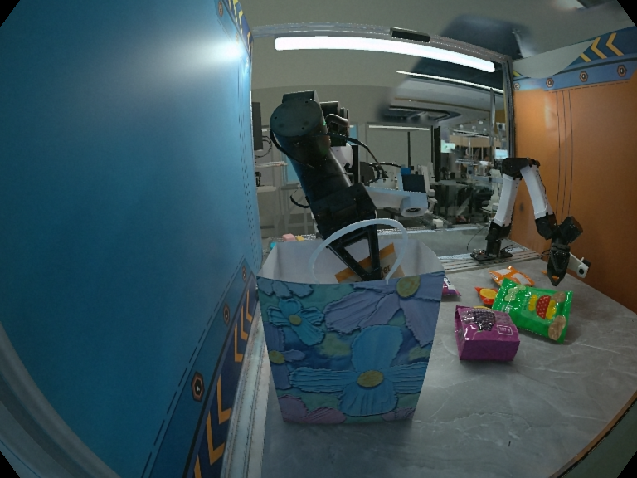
Question: which one closer to camera, the floral paper bag @ (342,350) or the green snack bag @ (554,312)?
Answer: The floral paper bag

Question: If I'm looking through this camera, how far away is the purple snack bag @ (473,337)?
Answer: 432 millimeters

Question: Estimate how far the purple snack bag @ (473,337) lies from pixel (519,413) in the physical scene.
Answer: 185 millimeters

Question: Camera-to-pixel (286,361) range?
Answer: 306 millimeters

